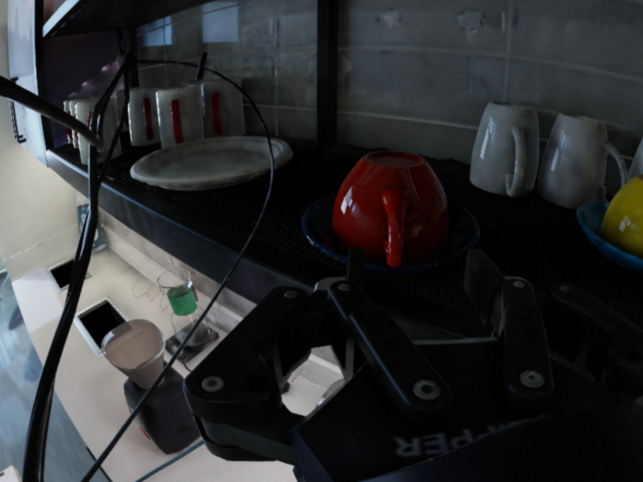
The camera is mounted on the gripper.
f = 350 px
breadth of the red cup at (378, 197)	8.3 cm.
the glass coffee carafe at (176, 291) camera range	83.3 cm.
range to the white cup at (571, 170)	32.9 cm.
